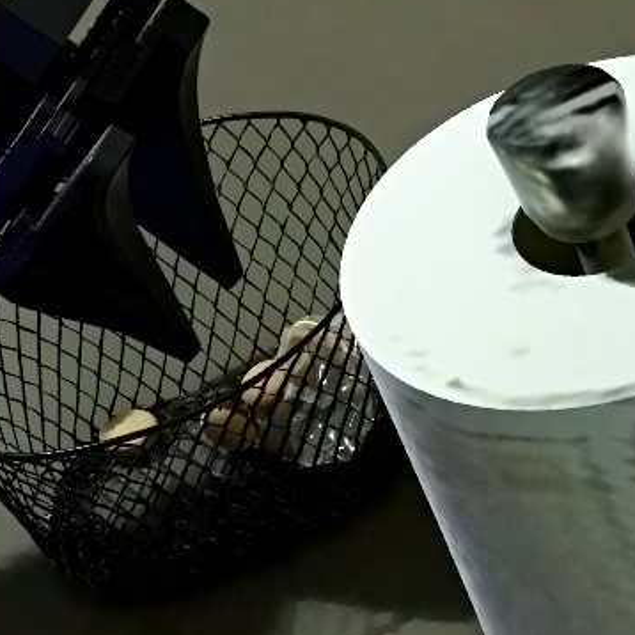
(1) Which is closer to where the photo was taken from, the black wire basket at (304,518) or the surface at (254,15)?
A. the surface at (254,15)
B. the black wire basket at (304,518)
Solution: B
(2) In this photo, does the surface at (187,602) lie less than 2 feet from the point the shot was taken from?
A. No
B. Yes
Solution: A
(3) How far off is the silver paper towel holder at (554,116) from whoever took this picture?
A. 3.7 feet
B. 2.6 feet
Solution: B
(4) How far away does the surface at (93,350) sit from the point where this was shot?
A. 9.9 feet
B. 4.6 feet
Solution: B
(5) Work out how far the surface at (318,454) is from the camera's viewpoint.
A. 7.4 feet
B. 4.0 feet
Solution: B
(6) How far from the camera would you say the surface at (362,557) is?
A. 2.0 feet
B. 1.0 feet
C. 4.0 feet
Solution: C
